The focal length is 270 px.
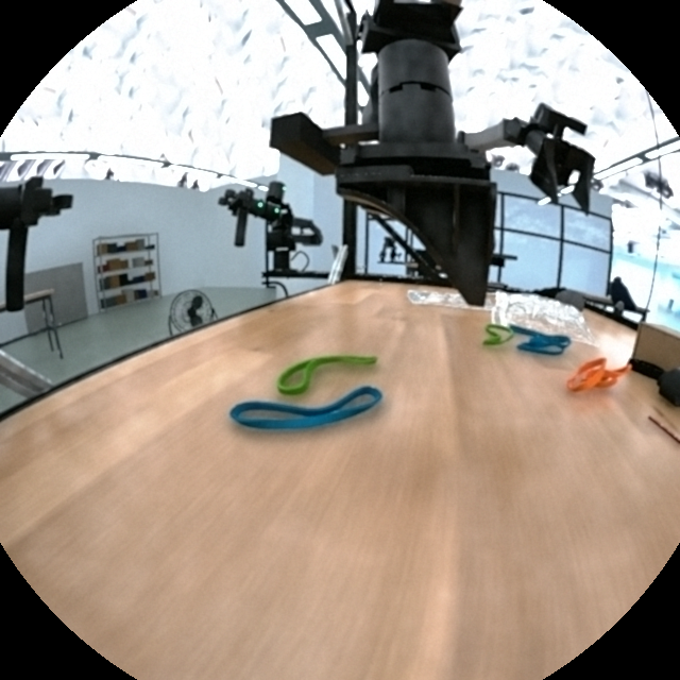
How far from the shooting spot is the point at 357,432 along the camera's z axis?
117 millimetres

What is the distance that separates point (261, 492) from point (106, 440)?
0.085m

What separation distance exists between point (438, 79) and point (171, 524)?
27.5 centimetres

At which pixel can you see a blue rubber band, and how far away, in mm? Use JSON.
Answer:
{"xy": [325, 415], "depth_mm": 120}

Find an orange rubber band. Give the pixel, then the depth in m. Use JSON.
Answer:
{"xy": [599, 374], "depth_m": 0.129}

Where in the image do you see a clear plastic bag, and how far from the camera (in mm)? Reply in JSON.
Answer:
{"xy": [556, 320], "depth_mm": 280}

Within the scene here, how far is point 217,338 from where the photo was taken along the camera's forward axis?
9.55 inches

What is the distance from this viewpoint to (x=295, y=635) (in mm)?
35

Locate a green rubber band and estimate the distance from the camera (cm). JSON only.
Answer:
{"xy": [285, 390], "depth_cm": 14.3}

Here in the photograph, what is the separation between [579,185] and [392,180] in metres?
0.483

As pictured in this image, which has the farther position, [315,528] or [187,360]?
[187,360]

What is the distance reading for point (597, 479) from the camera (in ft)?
0.221

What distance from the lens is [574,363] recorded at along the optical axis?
0.187 m

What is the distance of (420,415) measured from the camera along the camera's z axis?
0.423 feet

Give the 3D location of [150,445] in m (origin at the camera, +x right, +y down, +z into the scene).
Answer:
(-0.084, 0.047, 0.094)

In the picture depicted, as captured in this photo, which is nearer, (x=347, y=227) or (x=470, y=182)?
(x=470, y=182)

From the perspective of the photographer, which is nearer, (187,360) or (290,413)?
(290,413)

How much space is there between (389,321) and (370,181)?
189mm

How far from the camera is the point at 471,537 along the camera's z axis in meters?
0.061

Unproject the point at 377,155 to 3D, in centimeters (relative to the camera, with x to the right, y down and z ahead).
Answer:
(2.3, -11.3, 14.0)

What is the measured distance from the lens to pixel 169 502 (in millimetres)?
69
